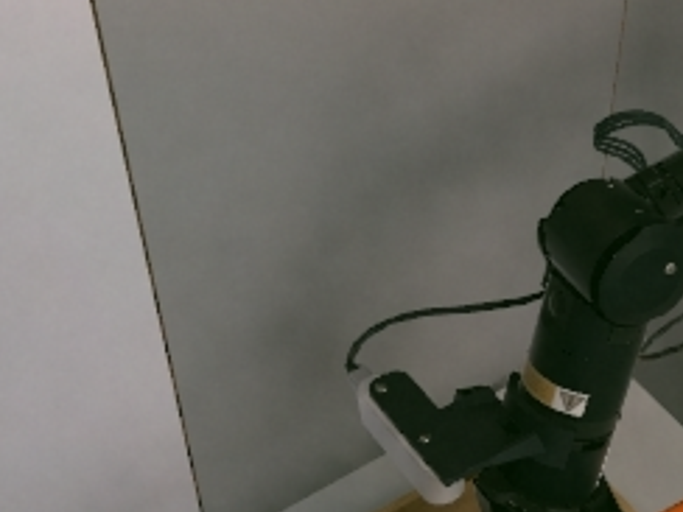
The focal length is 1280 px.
[INFO] distance from camera to the spot at <401, 18>: 0.815m
[INFO] the spot at <286, 197> z-depth: 0.850m
[INFO] the spot at <177, 317>–the spot at <261, 463> distance: 0.199m
[INFO] the spot at <244, 351> distance from the spot at <480, 334>: 0.253m
[INFO] lens-to-spot at <244, 351> distance: 0.918m
[INFO] depth excess of the spot at <480, 334> over the spot at <177, 317>: 0.233m
[INFO] distance camera to the spot at <261, 463>: 1.010m
[INFO] the spot at <544, 412> camera range: 0.657m
